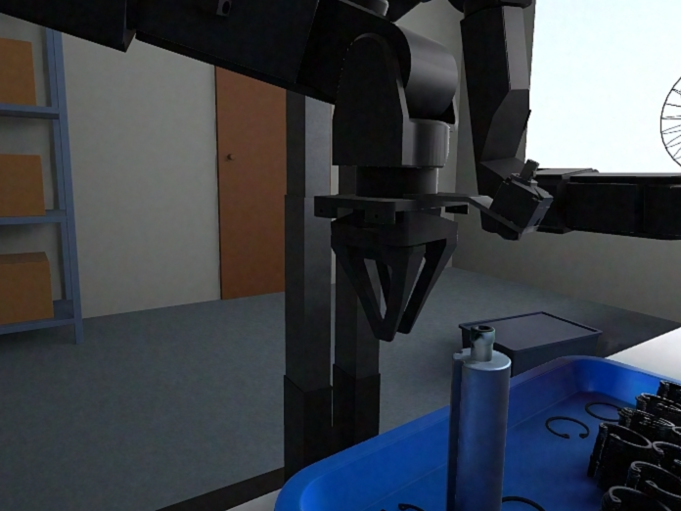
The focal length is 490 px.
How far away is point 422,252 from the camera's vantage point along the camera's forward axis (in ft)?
1.021

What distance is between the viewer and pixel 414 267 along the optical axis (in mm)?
314

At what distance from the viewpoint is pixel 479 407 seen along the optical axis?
0.250 metres

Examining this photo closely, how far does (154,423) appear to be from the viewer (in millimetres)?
1910

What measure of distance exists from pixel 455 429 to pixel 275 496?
0.491 ft

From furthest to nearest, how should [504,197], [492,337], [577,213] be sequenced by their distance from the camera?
[577,213]
[504,197]
[492,337]

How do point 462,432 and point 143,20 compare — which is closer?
point 462,432

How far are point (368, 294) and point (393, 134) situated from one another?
0.114m

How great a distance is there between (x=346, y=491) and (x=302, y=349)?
1.526ft

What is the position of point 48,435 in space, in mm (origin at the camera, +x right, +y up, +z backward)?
(-1006, -626, -1848)

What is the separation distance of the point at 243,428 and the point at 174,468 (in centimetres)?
28.7

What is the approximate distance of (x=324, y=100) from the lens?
0.351 m

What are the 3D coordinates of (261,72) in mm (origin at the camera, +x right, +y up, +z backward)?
(-51, 123, -336)

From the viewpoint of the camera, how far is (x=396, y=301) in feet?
1.071

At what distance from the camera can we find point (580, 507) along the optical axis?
1.039 feet

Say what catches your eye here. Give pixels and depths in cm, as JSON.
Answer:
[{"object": "upright cylinder", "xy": [468, 407], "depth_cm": 25.2}]

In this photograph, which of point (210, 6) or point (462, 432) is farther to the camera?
point (210, 6)

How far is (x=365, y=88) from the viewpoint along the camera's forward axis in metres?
0.299
